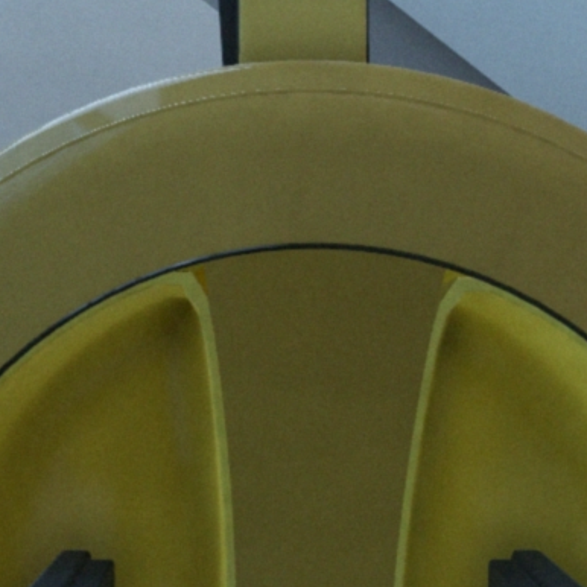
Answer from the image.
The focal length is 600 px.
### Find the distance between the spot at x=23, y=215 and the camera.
6.7 cm

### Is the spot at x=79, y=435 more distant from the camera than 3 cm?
yes

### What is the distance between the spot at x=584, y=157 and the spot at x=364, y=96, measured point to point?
2.7 cm

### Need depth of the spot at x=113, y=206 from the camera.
6.7 cm

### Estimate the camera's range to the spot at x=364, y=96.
7.1 cm

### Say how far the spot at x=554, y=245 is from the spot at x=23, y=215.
6.0 cm

